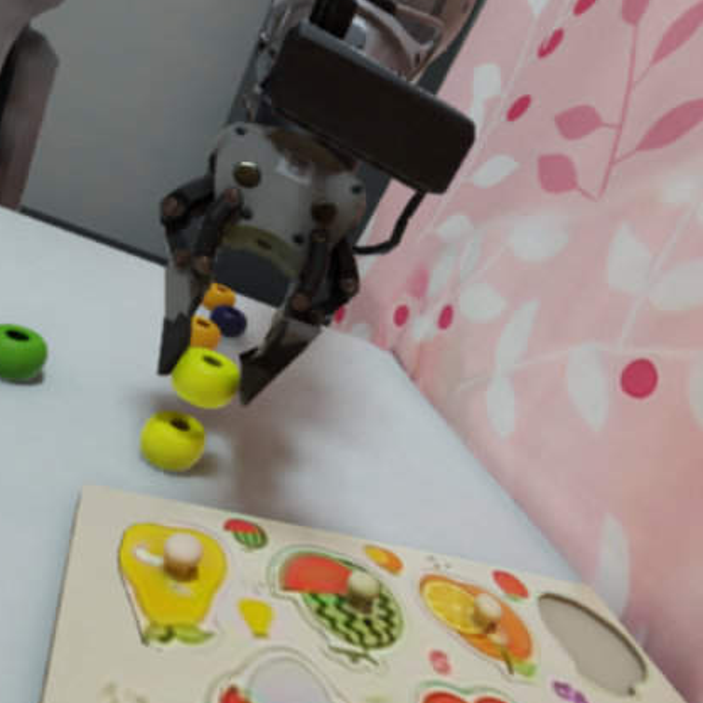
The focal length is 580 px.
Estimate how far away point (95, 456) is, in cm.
26.1
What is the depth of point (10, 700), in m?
0.155
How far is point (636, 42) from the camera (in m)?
0.449
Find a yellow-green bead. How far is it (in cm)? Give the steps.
Location: (214, 385)
Endpoints: (177, 364), (235, 393)
Span in the image = sqrt((235 - 177)^2 + (393 - 364)^2) = 65 px
Physical span ≈ 3.0 cm
Distance = focal length * physical span / span in the image = 580 * 3.0 / 65 = 26.8 cm
